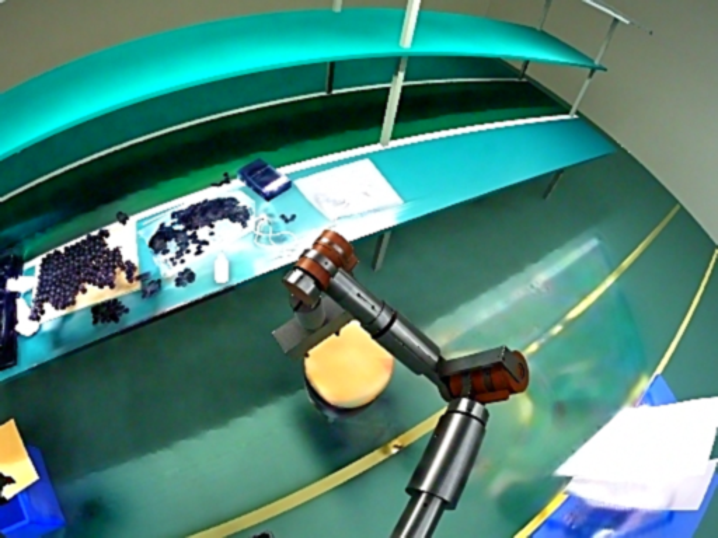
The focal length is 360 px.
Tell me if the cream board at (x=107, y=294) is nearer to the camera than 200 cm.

yes

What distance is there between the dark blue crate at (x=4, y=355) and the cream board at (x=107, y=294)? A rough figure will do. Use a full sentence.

The dark blue crate at (x=4, y=355) and the cream board at (x=107, y=294) are 44 cm apart.

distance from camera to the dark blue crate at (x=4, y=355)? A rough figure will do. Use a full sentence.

The distance between the camera and the dark blue crate at (x=4, y=355) comes out to 70 cm.

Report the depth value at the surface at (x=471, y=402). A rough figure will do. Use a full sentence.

Looking through the camera, the surface at (x=471, y=402) is about 47 cm away.

